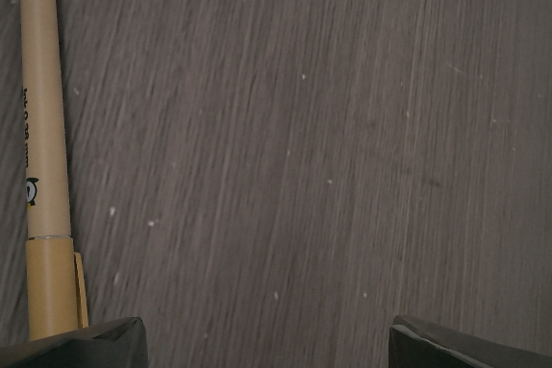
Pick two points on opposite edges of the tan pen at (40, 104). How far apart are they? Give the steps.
True span ≈ 1.1 cm
Edge pixels: (24, 105), (62, 104)
Apparent span = √((62 − 24)² + (105 − 104)²) = 38 px
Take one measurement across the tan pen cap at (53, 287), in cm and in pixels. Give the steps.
True span ≈ 1.7 cm
Edge pixels: (28, 289), (84, 286)
Apparent span = √((84 − 28)² + (289 − 286)²) = 56 px
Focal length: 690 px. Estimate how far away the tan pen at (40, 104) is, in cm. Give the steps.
Depth = focal length × true span ÷ apparent span = 690 × 1.1 ÷ 38 = 20.0 cm
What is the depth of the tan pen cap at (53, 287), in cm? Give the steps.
Depth = focal length × true span ÷ apparent span = 690 × 1.7 ÷ 56 = 20.9 cm
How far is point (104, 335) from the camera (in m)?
0.089
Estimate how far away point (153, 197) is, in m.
0.234
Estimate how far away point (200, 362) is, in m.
0.238
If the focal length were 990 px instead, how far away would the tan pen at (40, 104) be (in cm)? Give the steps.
Depth = focal length × true span ÷ apparent span = 990 × 1.1 ÷ 38 = 28.7 cm
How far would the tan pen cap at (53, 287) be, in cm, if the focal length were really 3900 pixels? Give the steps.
Depth = focal length × true span ÷ apparent span = 3900 × 1.7 ÷ 56 = 118.4 cm
